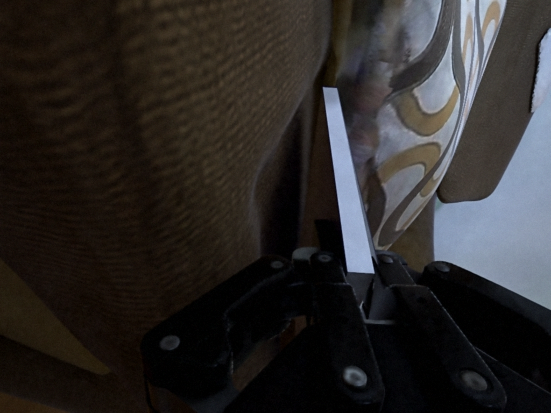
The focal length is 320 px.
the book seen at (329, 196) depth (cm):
16.8
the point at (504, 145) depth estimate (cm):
71.6
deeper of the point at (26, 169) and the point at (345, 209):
point at (345, 209)
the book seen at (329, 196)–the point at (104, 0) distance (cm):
12.7
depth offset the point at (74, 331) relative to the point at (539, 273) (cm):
-102.2
